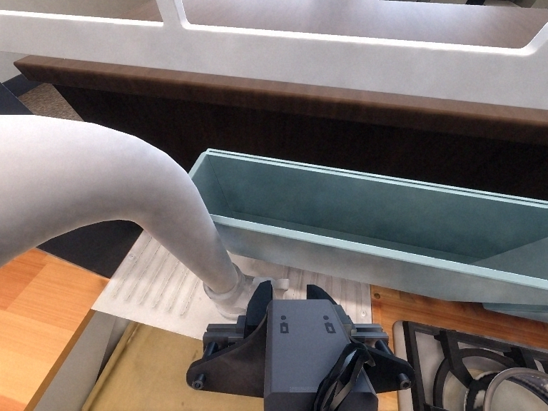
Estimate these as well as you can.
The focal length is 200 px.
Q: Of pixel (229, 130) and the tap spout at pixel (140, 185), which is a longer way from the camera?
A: pixel (229, 130)
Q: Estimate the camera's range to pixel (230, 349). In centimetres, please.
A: 8.8 cm
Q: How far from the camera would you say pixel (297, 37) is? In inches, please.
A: 3.1 in
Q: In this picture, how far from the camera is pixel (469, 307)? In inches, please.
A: 9.2 in
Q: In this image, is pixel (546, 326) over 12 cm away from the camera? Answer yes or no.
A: yes
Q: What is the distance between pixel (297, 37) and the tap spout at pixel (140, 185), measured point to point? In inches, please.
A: 3.1 in
